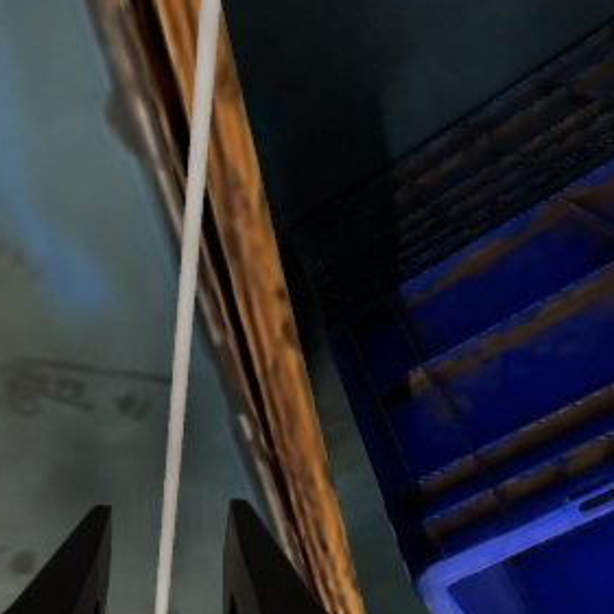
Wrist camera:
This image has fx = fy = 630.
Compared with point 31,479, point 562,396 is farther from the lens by three hundred sixty-two millimetres.
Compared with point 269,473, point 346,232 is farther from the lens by seven hundred seventy millimetres.
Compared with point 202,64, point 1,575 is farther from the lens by thirty-six millimetres.
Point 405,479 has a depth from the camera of four hundred sixty millimetres.
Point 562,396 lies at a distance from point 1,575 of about four hundred twenty-four millimetres.
